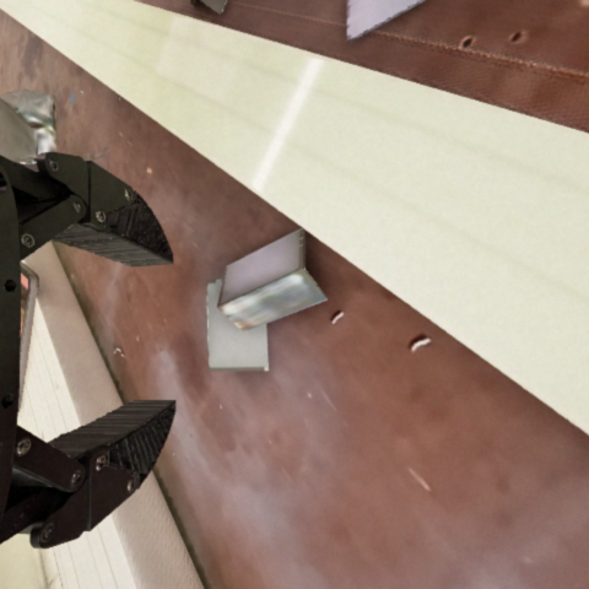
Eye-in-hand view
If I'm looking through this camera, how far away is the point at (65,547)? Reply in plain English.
I'd estimate 27.8 cm.
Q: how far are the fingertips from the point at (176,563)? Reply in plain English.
Estimated at 16.7 cm.
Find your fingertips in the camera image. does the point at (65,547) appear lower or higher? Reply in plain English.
In the camera image, the point at (65,547) appears lower than the fingertips.
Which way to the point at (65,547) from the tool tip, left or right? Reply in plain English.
I'd say left.
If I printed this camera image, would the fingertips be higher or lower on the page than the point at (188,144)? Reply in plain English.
In the camera image, the fingertips appear lower than the point at (188,144).
